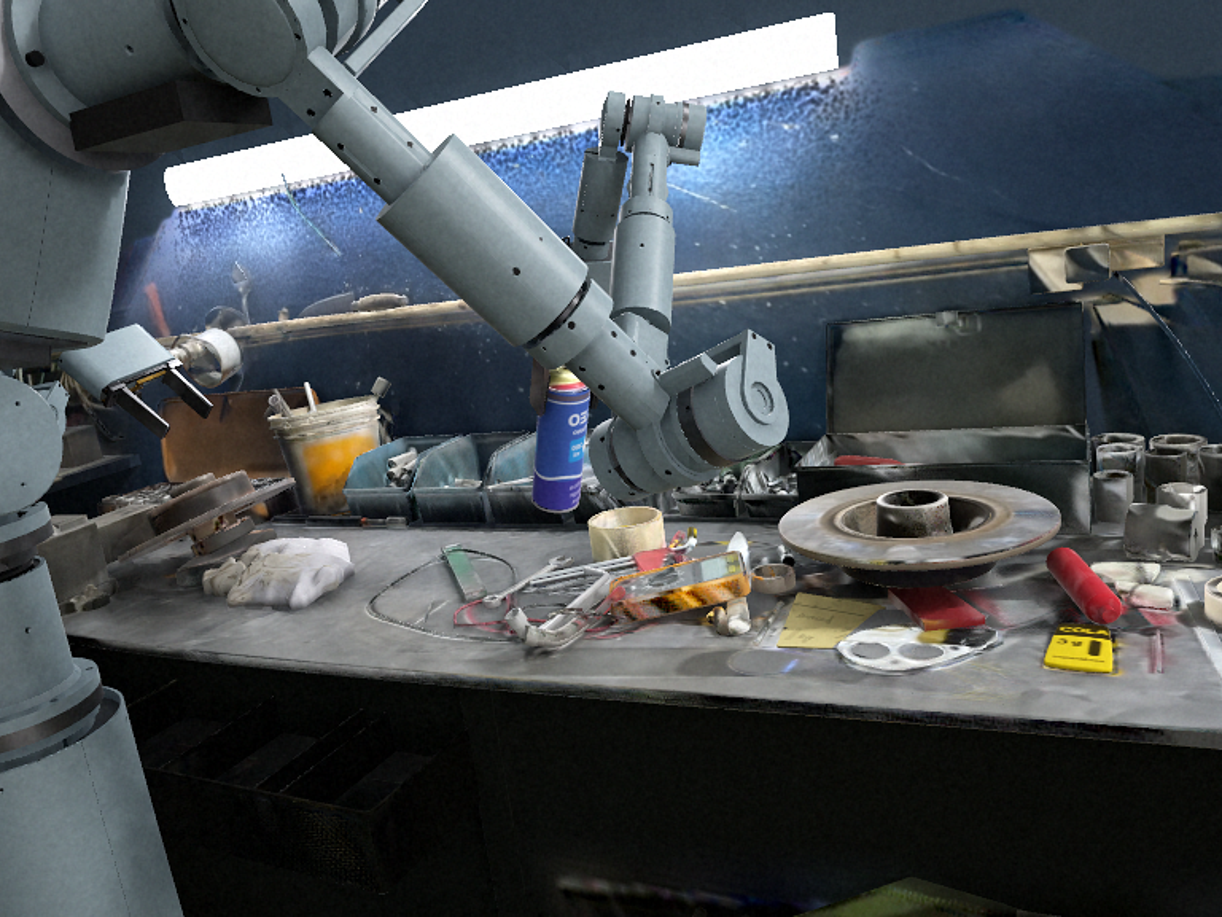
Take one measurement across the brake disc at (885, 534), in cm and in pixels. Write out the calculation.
Actual size ≈ 24.7 cm
Endpoints: (779, 534), (1056, 534)
Size in pixels = 1056 - 779 = 277 px
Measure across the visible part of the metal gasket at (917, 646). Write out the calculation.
Actual size ≈ 11.9 cm
Endpoints: (836, 646), (984, 646)
Size in pixels = 984 - 836 = 148 px
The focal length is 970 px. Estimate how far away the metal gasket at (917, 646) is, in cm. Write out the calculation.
Depth = focal length × actual size / size in pixels = 970 × 11.9 / 148 = 78.0 cm
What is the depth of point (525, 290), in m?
0.61
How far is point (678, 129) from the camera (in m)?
0.88
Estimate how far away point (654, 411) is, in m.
0.67
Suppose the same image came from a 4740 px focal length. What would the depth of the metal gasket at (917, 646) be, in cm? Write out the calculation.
Depth = focal length × actual size / size in pixels = 4740 × 11.9 / 148 = 381.1 cm
